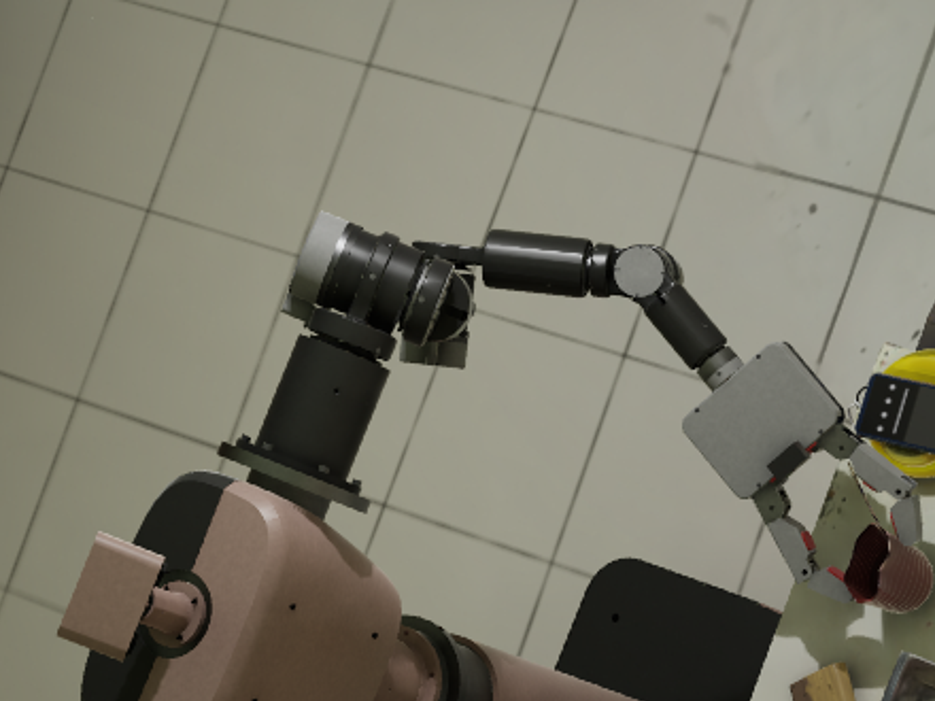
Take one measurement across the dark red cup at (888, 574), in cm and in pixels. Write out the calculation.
Actual size ≈ 7.3 cm
Endpoints: (871, 605), (905, 546)
Size in pixels = √((905 − 871)² + (605 − 546)²) = 68 px
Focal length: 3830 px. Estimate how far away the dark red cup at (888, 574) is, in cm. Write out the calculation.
Distance from the camera = focal length × actual size / size in pixels = 3830 × 7.3 / 68 = 411.2 cm
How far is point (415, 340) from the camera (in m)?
3.959
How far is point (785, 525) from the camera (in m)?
4.105
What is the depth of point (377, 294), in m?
3.933
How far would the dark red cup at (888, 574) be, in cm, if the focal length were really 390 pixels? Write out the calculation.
Distance from the camera = focal length × actual size / size in pixels = 390 × 7.3 / 68 = 41.9 cm
